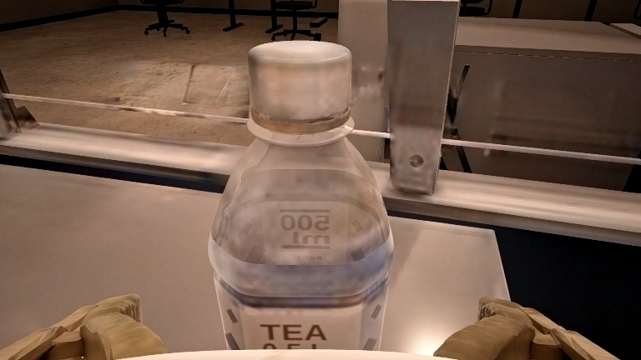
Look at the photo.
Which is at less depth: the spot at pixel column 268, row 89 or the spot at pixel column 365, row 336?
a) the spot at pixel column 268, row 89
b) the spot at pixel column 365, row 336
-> a
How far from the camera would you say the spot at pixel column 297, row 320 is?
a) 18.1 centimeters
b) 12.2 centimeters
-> b
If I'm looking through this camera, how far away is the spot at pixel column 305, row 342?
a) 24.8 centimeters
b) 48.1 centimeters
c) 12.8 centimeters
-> c
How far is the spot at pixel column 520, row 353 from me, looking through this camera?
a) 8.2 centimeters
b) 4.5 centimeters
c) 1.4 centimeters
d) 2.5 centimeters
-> a
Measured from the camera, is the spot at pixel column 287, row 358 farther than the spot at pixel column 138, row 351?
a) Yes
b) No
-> b
